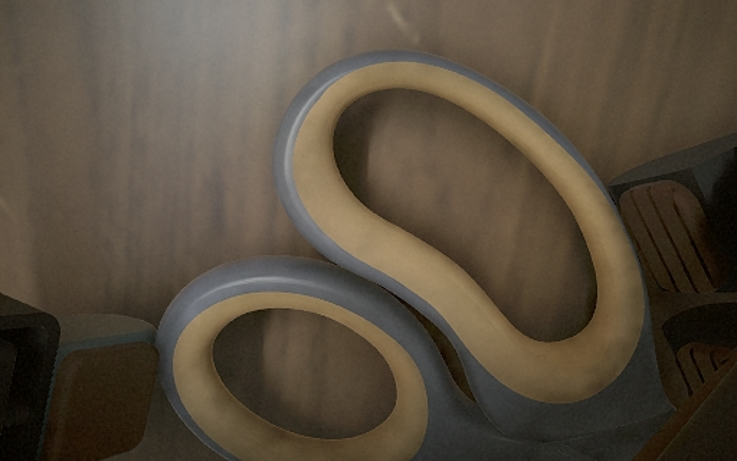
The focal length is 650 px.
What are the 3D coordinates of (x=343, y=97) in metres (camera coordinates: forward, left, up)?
(0.099, 0.004, 0.020)

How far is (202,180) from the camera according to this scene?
129 millimetres

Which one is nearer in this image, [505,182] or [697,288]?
[697,288]

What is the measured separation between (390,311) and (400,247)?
0.012 m

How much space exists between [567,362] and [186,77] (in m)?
0.087

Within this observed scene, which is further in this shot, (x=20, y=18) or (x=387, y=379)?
(x=387, y=379)

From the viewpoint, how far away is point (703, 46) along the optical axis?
119mm

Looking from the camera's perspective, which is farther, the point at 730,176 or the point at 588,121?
the point at 588,121

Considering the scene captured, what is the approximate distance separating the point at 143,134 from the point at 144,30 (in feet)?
0.064

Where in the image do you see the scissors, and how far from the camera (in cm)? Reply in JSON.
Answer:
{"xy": [566, 409], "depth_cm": 11.1}

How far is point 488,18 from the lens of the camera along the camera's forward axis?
4.66 inches

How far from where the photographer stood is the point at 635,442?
0.121 m

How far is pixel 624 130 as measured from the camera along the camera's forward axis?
0.406 ft

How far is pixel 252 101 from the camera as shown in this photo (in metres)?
0.124

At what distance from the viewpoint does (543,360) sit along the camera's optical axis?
0.368 feet

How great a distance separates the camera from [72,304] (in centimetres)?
13.8

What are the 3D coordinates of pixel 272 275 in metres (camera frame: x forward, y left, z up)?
(0.108, 0.016, -0.007)

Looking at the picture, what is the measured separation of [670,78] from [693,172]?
0.040 meters
